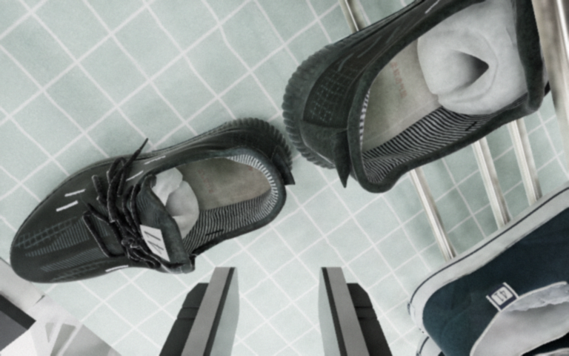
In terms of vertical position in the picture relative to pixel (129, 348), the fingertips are further up.
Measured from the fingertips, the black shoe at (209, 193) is 0.197 metres away.
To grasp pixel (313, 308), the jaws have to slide right.
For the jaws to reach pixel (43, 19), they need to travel 0.199 metres left, 0.111 metres up and 0.201 metres forward.
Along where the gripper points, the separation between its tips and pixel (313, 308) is 0.212 metres.
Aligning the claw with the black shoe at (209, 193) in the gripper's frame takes 0.068 metres left and 0.037 metres down.
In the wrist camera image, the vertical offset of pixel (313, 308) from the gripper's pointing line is 0.203 metres down.
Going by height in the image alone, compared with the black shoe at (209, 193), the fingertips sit lower.
